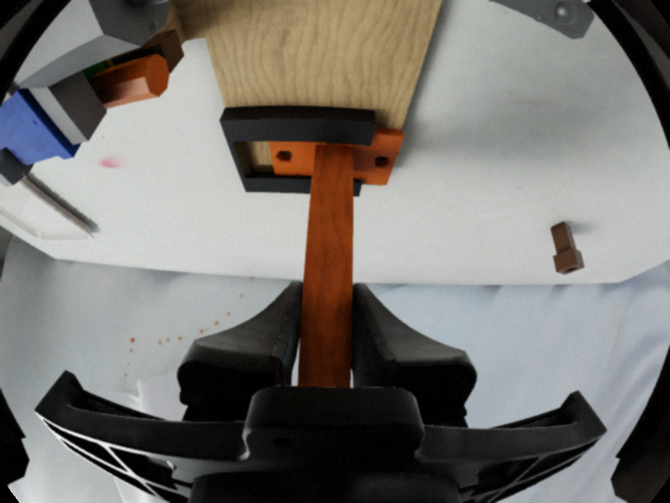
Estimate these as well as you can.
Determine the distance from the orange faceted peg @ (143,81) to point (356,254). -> Close to 29.0 cm.
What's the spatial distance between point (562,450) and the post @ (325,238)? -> Estimated: 11.2 cm.
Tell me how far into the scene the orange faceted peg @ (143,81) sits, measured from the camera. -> 4.9 cm, roughly.
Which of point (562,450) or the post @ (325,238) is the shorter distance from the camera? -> Pretty sure it's point (562,450).
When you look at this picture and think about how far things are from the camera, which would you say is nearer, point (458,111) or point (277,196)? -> Point (458,111) is closer.
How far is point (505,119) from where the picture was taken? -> 12.4 cm.
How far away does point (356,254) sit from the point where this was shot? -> Maybe 32.6 cm.
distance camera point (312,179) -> Somewhere near 13.0 cm.
